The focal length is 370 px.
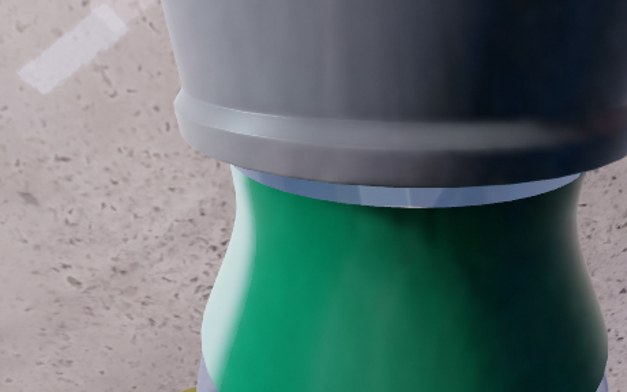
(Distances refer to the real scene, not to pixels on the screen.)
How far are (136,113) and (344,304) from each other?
0.386ft

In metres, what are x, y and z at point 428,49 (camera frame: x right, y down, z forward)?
(0.005, -0.006, 0.016)

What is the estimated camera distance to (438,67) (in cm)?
1.6

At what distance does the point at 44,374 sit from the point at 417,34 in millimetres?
199

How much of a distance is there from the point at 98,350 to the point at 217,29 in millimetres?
171

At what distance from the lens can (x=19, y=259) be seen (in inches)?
5.90

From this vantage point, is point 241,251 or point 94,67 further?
point 94,67

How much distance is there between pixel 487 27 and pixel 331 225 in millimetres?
14

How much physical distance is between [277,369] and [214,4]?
2.4cm

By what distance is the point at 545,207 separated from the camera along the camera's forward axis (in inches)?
0.88

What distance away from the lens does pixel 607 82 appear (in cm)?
1.7

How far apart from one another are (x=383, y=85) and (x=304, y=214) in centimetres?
1.1

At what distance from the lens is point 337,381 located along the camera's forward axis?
25mm

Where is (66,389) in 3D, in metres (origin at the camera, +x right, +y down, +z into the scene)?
(-0.093, 0.078, 0.169)

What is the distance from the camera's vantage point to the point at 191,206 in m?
0.134

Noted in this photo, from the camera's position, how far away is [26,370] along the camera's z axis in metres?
0.167

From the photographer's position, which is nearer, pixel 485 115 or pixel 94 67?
pixel 485 115

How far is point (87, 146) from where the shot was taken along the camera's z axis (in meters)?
0.132

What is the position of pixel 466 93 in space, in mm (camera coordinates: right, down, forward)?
(7, -5, 17)

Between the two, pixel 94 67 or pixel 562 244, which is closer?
pixel 562 244

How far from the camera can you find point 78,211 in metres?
0.141
